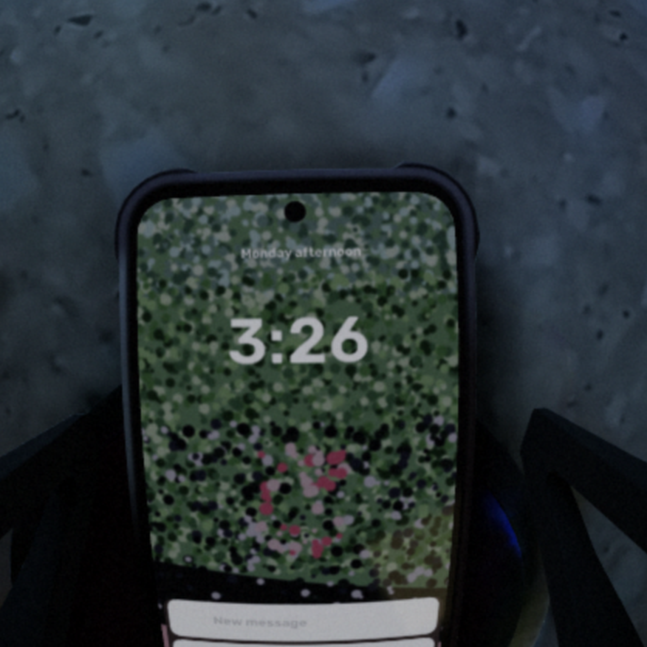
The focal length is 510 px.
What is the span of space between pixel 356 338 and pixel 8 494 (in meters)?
0.076

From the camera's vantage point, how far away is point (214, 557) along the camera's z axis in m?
0.111

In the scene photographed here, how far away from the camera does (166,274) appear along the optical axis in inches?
4.29

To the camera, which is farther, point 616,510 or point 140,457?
point 140,457

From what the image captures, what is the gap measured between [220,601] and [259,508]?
1.12 inches

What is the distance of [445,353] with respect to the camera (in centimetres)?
11.2

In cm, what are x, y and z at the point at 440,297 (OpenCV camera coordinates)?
(2.6, -0.5, 11.1)

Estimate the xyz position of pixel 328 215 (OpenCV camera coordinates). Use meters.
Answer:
(0.001, -0.023, 0.110)

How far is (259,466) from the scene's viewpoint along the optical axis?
111 mm

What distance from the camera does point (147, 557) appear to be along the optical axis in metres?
0.111

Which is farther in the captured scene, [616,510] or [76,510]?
[76,510]

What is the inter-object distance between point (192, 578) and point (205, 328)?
0.062 m

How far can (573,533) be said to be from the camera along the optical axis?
9.2 centimetres

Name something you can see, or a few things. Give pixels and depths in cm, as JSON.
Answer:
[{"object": "smartphone", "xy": [304, 369], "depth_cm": 11.1}]

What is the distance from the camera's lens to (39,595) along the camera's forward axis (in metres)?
0.081

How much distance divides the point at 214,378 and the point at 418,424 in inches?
1.83

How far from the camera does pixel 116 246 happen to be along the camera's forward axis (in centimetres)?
10.8
